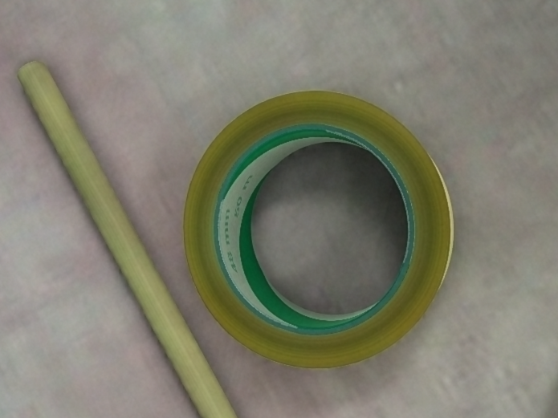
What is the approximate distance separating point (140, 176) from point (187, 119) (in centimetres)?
3.3

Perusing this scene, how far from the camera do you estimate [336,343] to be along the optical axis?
1.083ft

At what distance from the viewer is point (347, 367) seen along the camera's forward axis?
1.235 feet

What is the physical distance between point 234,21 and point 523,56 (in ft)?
0.408

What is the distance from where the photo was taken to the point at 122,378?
39.9cm

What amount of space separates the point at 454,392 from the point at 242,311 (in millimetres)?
98

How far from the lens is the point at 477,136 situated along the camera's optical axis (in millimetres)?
365

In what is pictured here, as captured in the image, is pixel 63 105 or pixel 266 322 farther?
pixel 63 105

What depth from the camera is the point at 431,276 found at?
0.323m

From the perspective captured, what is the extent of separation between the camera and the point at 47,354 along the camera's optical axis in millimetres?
408

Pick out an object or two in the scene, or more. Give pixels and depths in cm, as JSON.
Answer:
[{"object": "wooden drumstick", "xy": [132, 249], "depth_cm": 38.6}, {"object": "yellow tape roll", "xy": [237, 184], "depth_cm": 35.0}]

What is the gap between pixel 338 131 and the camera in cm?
33.0

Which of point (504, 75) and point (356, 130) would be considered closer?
point (356, 130)

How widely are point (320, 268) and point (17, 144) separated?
0.155m

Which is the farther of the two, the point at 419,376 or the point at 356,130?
the point at 419,376

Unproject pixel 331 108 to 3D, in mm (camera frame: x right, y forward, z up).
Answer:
(20, 331, 38)

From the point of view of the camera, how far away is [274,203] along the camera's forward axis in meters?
0.385

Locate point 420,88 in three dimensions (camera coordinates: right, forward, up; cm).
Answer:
(5.9, 37.1, 5.0)
